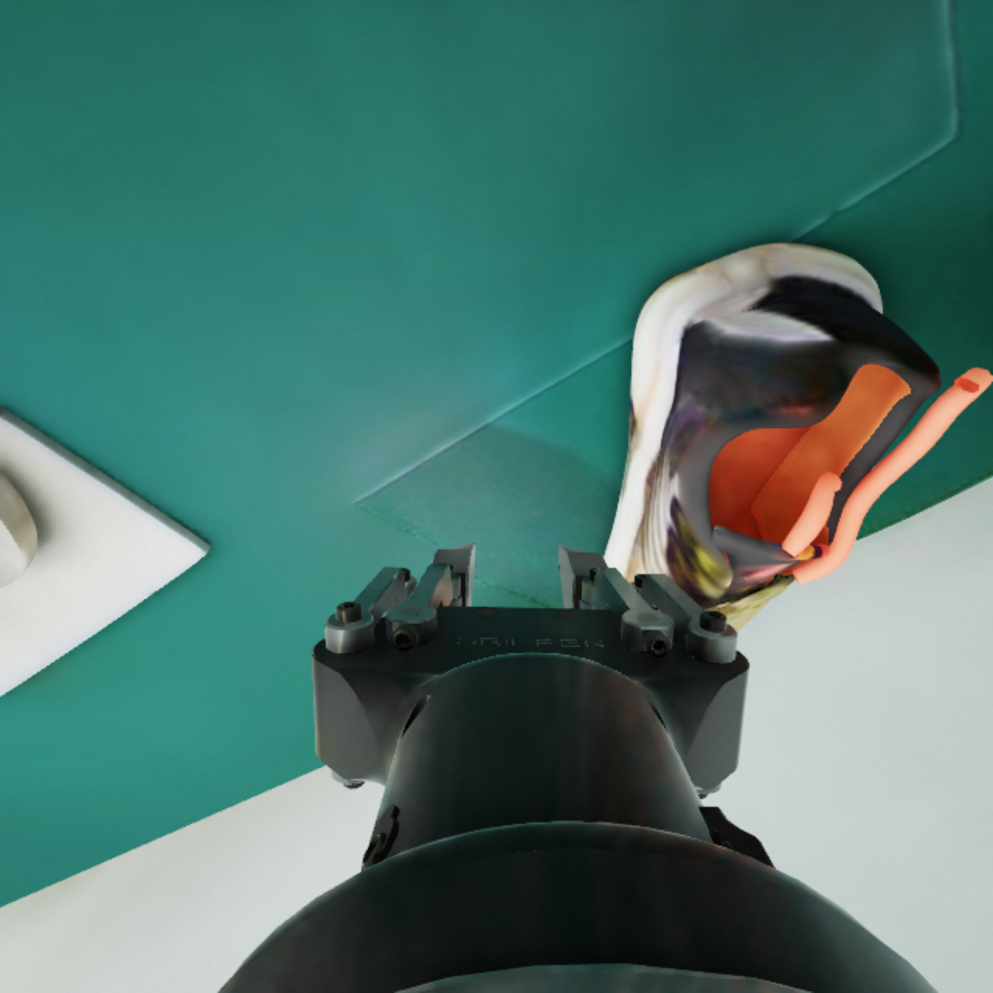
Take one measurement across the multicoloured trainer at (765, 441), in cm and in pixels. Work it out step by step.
Real size ≈ 14.5 cm
Edges: (634, 333), (862, 521)
Size in pixels = √((862 - 634)² + (521 - 333)²) = 296 px
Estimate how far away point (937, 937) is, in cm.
36.7
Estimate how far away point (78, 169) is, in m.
0.223
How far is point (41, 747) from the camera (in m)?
0.463
